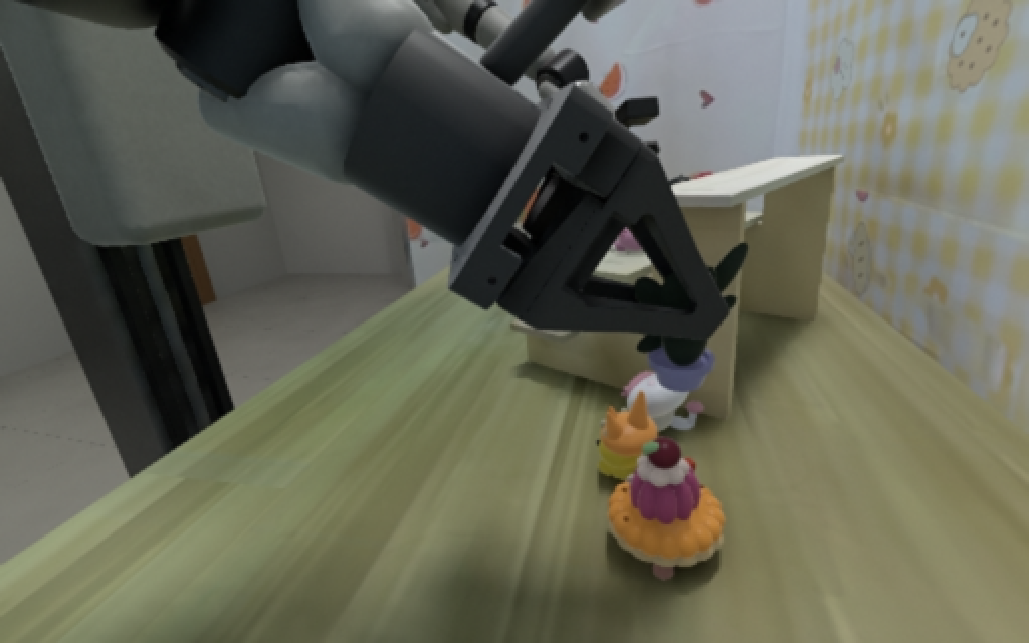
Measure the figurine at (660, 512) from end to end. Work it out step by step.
True size ≈ 4.9 cm
Edges: (619, 542), (700, 484)
Apparent size = √((700 - 619)² + (542 - 484)²) = 100 px
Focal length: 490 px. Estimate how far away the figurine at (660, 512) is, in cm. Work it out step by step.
Depth = focal length · true size / apparent size = 490 · 4.9 / 100 = 24.0 cm
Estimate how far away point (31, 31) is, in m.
0.389
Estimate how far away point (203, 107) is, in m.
0.177
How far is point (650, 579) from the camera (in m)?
0.237
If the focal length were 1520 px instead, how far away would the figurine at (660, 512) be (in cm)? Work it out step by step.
Depth = focal length · true size / apparent size = 1520 · 4.9 / 100 = 74.5 cm
